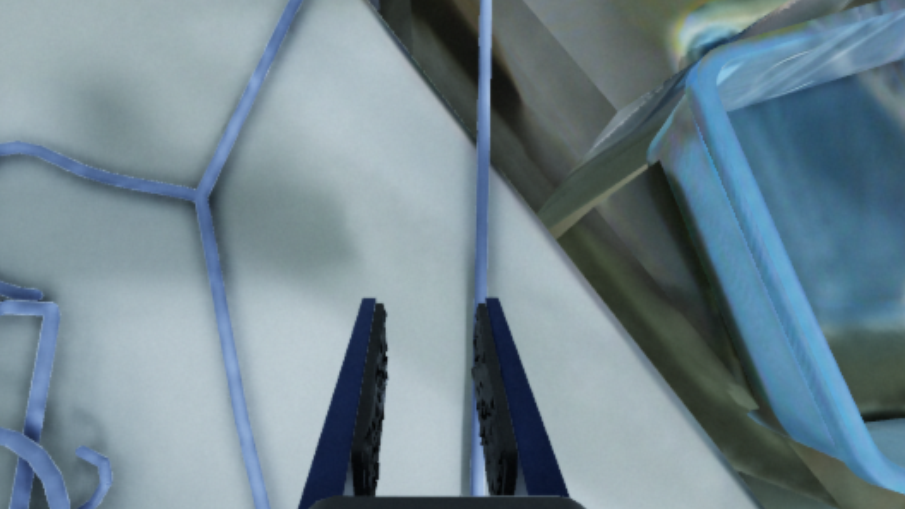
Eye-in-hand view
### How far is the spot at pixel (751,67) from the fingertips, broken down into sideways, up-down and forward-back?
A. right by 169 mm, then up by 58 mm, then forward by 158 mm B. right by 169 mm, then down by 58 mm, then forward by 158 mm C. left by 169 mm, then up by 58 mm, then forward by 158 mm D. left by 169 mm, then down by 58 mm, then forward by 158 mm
A

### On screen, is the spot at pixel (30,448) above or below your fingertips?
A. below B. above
A

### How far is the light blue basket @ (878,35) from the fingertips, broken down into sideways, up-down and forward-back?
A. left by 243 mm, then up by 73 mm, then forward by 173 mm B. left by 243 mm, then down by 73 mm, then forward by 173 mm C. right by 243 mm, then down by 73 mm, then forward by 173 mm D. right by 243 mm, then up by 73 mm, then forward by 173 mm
D

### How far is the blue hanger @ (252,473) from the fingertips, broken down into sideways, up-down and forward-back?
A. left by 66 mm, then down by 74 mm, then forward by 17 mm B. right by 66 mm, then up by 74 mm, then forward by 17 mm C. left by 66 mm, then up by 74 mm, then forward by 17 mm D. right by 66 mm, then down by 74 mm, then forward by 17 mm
A

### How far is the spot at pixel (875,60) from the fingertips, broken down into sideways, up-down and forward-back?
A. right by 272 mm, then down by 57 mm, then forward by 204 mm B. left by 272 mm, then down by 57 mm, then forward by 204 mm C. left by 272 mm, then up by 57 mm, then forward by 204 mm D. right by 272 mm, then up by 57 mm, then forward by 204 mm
D

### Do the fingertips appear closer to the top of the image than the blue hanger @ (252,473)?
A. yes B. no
A

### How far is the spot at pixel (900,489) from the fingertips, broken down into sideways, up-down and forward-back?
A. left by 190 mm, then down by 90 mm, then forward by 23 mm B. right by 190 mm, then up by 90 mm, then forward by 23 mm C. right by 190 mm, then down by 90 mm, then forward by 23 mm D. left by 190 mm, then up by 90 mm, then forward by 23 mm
C

